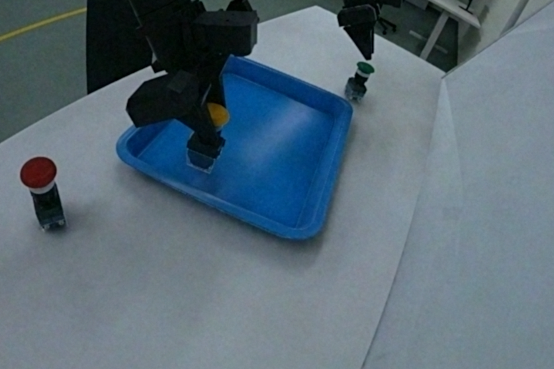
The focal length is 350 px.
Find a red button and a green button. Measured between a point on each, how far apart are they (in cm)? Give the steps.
Red button: at (43, 184), depth ≈ 25.9 cm
Green button: at (351, 92), depth ≈ 69.7 cm
Gap across the image ≈ 37.2 cm
Depth gap = 69.7 - 25.9 = 43.8 cm
Total distance = sqrt(gap across the image^2 + depth gap^2) = sqrt(37.2^2 + 43.8^2) = 57.5 cm
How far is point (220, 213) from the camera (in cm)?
40.2
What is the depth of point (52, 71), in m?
1.63
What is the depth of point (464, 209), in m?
0.42
